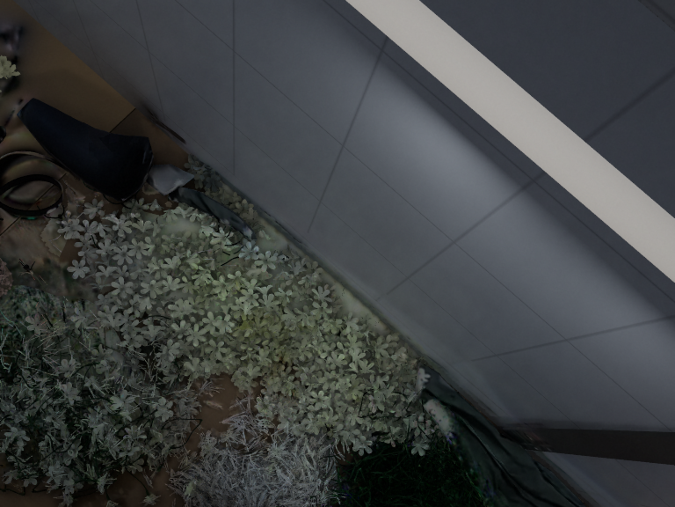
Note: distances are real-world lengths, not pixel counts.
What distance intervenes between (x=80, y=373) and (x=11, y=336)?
0.133 meters

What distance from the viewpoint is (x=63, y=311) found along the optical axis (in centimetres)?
108.9

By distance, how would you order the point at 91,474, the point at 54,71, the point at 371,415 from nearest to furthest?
the point at 91,474, the point at 371,415, the point at 54,71

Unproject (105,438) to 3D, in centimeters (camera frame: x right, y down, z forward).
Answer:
(-33.6, 26.9, 103.9)

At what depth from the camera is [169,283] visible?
1143mm

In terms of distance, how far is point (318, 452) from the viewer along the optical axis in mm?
1127

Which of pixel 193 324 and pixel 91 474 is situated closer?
pixel 91 474

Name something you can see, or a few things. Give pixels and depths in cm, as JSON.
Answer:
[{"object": "grey green cloth", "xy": [496, 454], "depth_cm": 114.2}]

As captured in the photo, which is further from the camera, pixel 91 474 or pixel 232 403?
pixel 232 403

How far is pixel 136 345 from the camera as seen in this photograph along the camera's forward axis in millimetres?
1121

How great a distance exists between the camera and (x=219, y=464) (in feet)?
3.585

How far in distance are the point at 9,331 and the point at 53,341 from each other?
71 millimetres

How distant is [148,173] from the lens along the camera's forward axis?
120.3 centimetres

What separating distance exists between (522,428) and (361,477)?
0.267 m

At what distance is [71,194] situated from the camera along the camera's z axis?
118.5 centimetres

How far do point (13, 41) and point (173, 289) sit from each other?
518mm

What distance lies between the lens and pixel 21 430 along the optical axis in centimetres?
104.7

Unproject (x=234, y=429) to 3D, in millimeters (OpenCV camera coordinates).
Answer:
(-165, 280, 1141)
